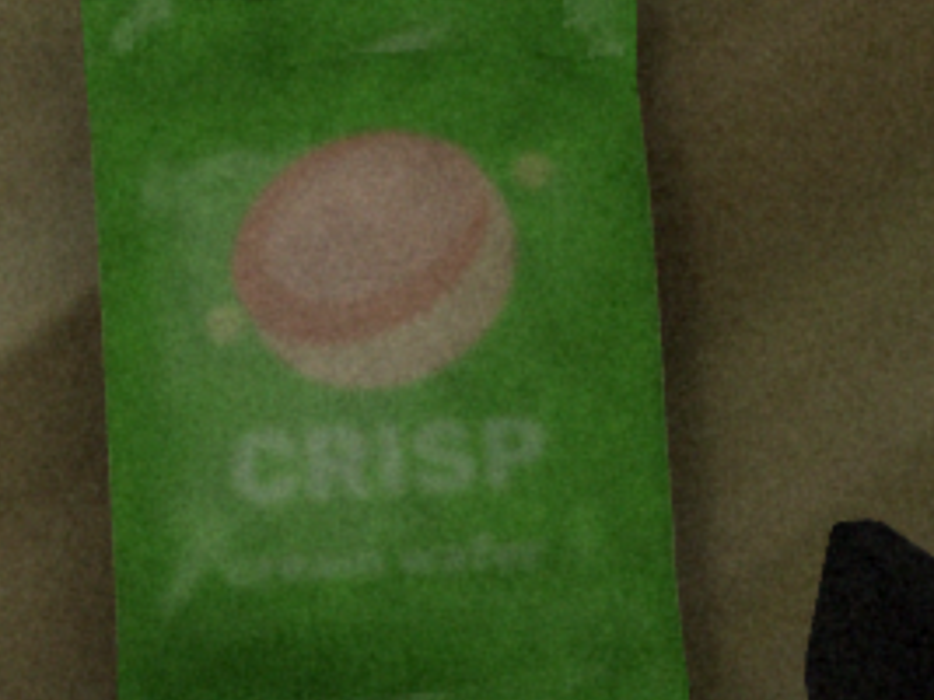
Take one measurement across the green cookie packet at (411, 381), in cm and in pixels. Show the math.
Physical size: about 4.9 cm
Endpoints: (105, 397), (664, 368)
Apparent size = sqrt((664 - 105)^2 + (397 - 368)^2) = 560 px
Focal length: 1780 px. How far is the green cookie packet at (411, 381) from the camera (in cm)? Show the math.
Depth = focal length * physical size / apparent size = 1780 * 4.9 / 560 = 15.6 cm
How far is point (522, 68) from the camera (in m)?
0.16
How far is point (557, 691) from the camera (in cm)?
15.7
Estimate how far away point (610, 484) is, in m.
0.15
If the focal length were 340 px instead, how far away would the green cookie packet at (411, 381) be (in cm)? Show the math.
Depth = focal length * physical size / apparent size = 340 * 4.9 / 560 = 3.0 cm
